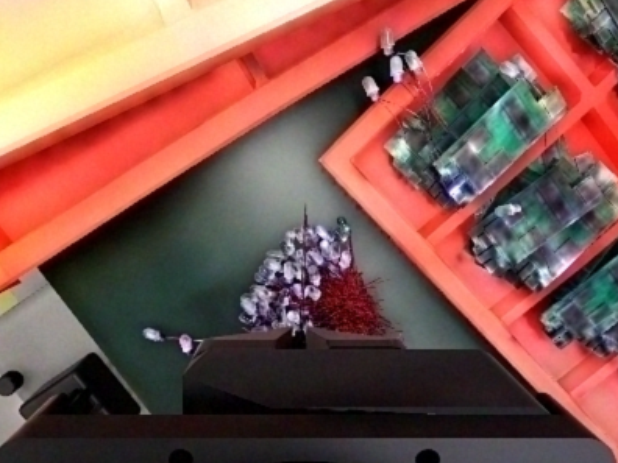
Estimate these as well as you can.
fingers to the circuit board seen at (607, 282) forward along the gripper's axis: 7.6cm
L/R offset from the jaws to the circuit board seen at (607, 282): right: 19.2cm
